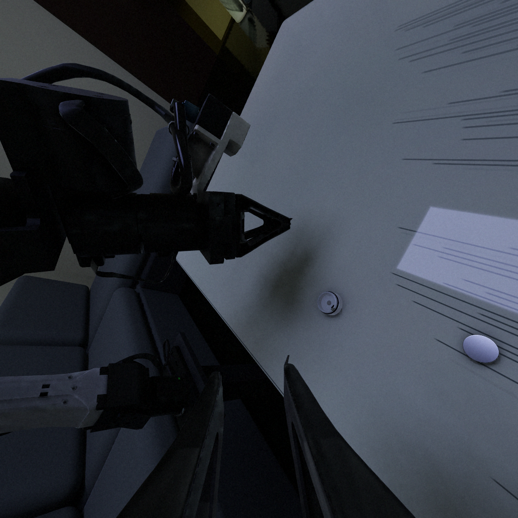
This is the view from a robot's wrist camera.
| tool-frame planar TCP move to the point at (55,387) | Left by 25.3 centimeters and down by 18.5 centimeters. |
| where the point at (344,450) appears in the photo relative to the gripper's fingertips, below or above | Below. |
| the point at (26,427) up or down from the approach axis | Down. |
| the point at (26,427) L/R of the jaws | Left. |
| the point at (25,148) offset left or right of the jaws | Left by 14.1 centimeters. |
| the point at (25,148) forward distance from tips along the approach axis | 9.9 centimeters. |
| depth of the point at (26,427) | 27.3 centimeters. |
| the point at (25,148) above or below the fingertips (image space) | Above. |
